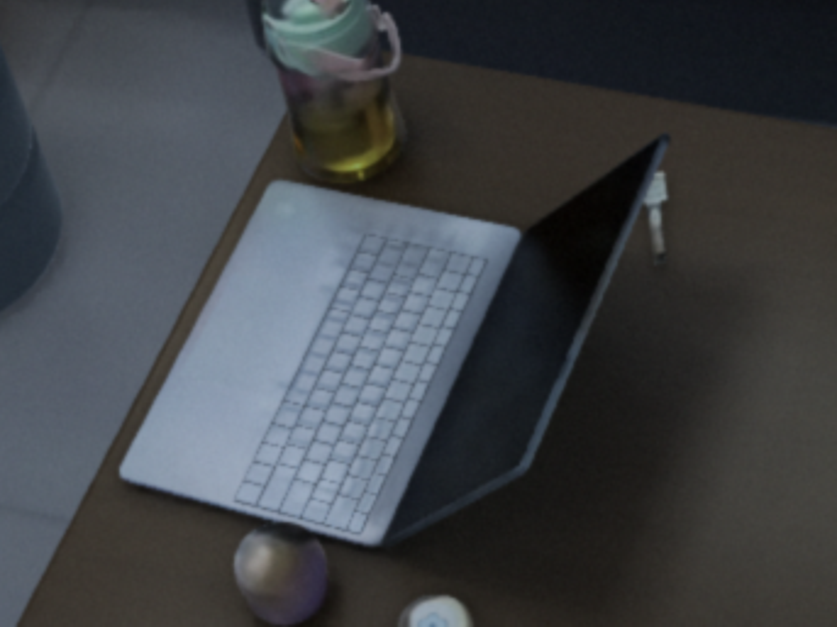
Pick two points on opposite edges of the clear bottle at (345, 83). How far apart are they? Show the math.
True span ≈ 9.2 cm
Opposite edges: (281, 90), (387, 79)
Apparent span = √((387 - 281)² + (90 - 79)²) = 107 px
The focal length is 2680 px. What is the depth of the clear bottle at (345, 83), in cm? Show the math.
Distance = focal length × true span / apparent span = 2680 × 9.2 / 107 = 230.4 cm
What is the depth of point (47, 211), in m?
2.909
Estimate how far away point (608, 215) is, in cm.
205.5
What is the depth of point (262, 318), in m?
2.245
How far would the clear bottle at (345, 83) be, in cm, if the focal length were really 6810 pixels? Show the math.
Distance = focal length × true span / apparent span = 6810 × 9.2 / 107 = 585.5 cm
